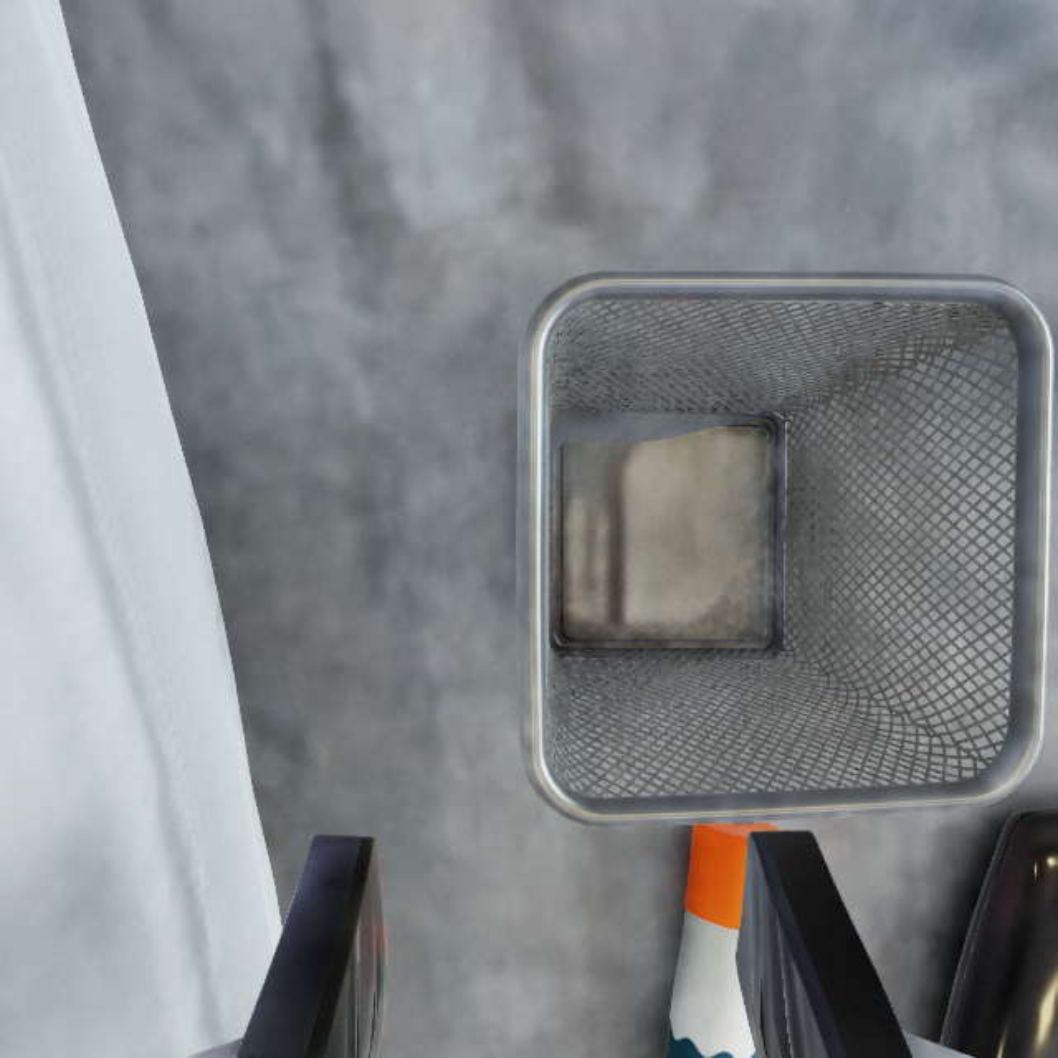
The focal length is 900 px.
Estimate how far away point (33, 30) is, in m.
0.113
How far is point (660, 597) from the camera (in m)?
0.262
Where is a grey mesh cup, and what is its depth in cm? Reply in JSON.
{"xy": [607, 529], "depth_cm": 26.0}
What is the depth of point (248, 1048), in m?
0.075
